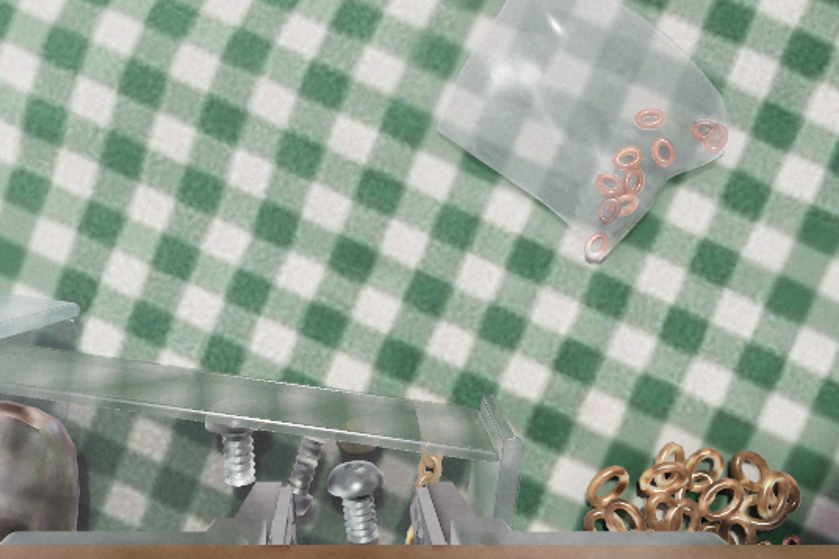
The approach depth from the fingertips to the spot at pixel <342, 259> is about 1.3 inches.
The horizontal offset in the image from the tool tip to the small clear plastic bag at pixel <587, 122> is 1.8 inches to the right.
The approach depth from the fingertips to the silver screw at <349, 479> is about 0.7 inches.
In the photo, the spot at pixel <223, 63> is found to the left of the gripper.
